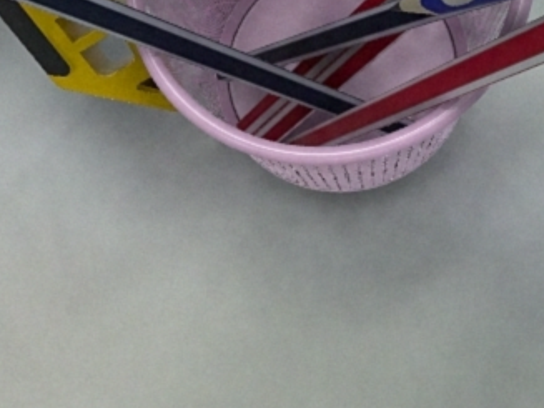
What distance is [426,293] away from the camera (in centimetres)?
26.7

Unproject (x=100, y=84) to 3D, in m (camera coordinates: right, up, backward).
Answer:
(-0.044, 0.031, -0.208)

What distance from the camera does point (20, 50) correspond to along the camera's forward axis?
29.0 cm

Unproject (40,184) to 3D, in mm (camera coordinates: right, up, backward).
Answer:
(-82, 7, -285)

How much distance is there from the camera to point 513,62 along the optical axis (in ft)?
0.471

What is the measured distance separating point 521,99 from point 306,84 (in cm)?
8.9

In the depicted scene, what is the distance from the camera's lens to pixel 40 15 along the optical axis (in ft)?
0.632

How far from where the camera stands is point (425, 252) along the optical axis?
10.54 inches

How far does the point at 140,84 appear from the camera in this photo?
0.725 feet

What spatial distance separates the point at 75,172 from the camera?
283mm

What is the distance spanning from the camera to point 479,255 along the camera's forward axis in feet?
0.872

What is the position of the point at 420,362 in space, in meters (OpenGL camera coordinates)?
(0.044, -0.047, -0.265)

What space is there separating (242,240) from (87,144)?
2.53 inches

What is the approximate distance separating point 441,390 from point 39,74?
170 millimetres

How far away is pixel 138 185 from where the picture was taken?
0.280 metres
